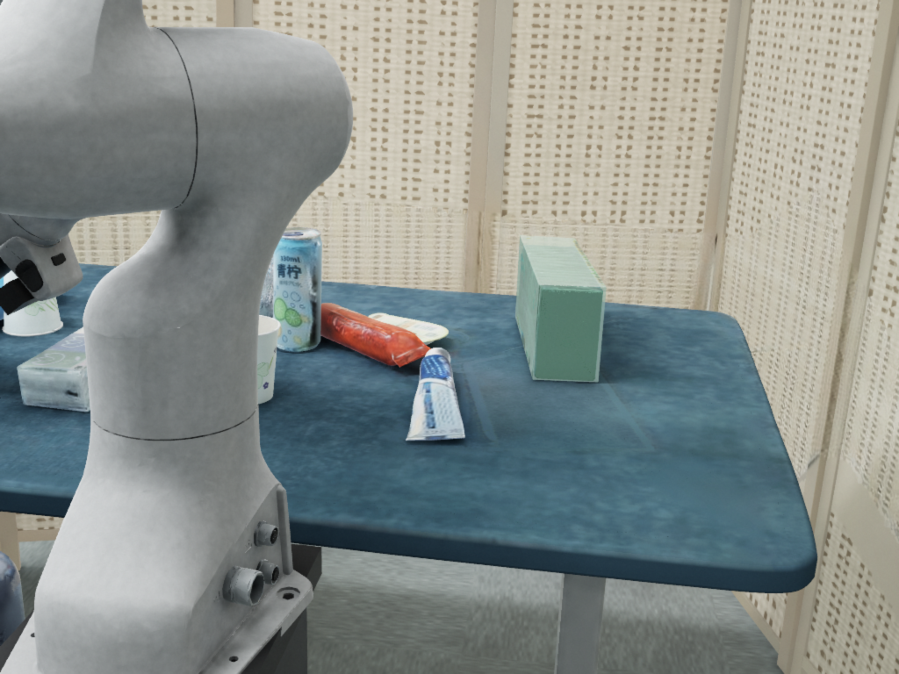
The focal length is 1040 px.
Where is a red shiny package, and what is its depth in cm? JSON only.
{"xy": [365, 331], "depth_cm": 124.5}
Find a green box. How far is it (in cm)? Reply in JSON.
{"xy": [571, 291], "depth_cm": 117.3}
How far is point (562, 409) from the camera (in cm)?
113.0
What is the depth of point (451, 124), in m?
2.047
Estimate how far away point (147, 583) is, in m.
0.628
